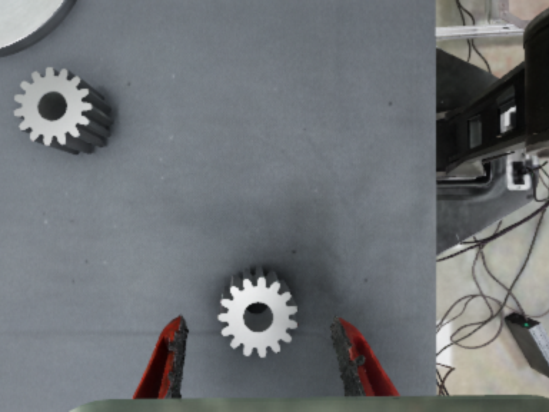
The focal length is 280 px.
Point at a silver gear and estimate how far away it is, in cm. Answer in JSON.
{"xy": [269, 324], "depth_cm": 14.5}
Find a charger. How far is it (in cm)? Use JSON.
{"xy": [522, 332], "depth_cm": 98.8}
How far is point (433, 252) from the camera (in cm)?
16.8
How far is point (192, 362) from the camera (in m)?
0.168
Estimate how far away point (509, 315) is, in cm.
104.2
